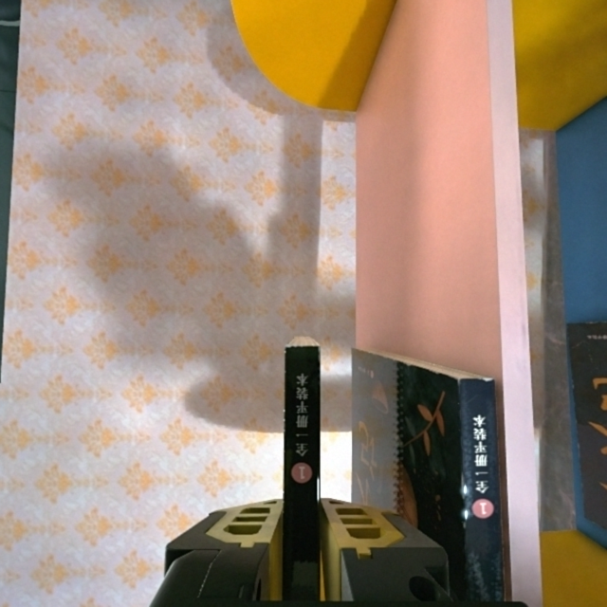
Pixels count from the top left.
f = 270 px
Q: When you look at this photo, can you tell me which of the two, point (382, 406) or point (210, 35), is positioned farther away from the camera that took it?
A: Point (210, 35).
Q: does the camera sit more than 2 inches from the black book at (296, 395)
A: Yep.
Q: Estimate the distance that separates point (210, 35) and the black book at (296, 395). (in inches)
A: 24.9 inches.
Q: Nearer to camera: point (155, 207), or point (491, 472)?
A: Point (491, 472).
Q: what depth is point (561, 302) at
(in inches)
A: 18.6 inches.
